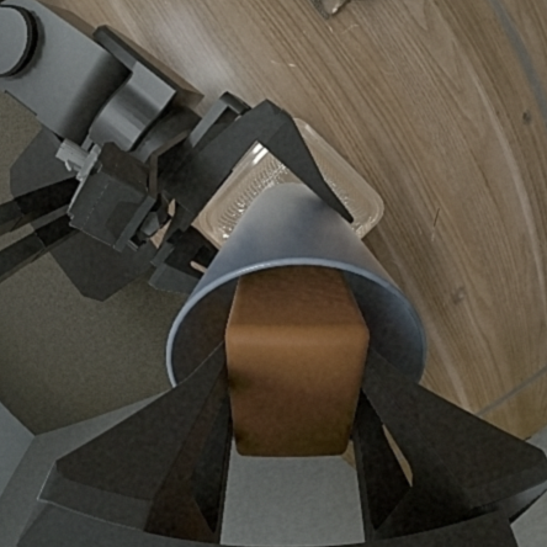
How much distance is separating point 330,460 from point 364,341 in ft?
3.014

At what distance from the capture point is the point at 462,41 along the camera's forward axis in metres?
0.252

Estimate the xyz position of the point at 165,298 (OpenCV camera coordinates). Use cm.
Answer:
(-45.7, 11.6, 140.2)

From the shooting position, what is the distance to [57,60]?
135mm

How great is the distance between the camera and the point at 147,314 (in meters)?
1.443

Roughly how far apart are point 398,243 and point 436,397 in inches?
12.07

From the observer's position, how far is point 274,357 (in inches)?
3.38

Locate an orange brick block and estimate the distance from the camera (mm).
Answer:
(313, 332), 85 mm

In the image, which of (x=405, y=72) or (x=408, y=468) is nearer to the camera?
(x=405, y=72)

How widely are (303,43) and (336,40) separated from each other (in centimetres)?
3.3

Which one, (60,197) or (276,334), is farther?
(60,197)

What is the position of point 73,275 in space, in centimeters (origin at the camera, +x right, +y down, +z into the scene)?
(-72.6, 3.0, 109.3)

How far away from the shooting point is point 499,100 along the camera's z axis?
0.905 feet

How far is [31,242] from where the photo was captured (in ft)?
2.068

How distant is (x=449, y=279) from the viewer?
0.368 meters

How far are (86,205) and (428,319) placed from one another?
0.397 metres

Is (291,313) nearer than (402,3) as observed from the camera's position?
Yes

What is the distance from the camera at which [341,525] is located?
25.82 inches
